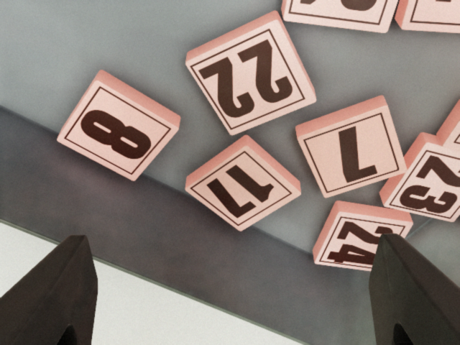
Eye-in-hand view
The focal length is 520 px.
> what sideways move puts the gripper in line with the number tile at (x=93, y=131)? Report lengths in m. Number only. Count left as positive.
0.046
> I want to know the distance between the gripper fingertips and the spot at pixel (x=284, y=2). Report lengths in m. Number only.
0.079
> how much to nudge the hand left or right for the spot at pixel (x=262, y=155)
Report lengths in m. Number only. Positive means left.
-0.010
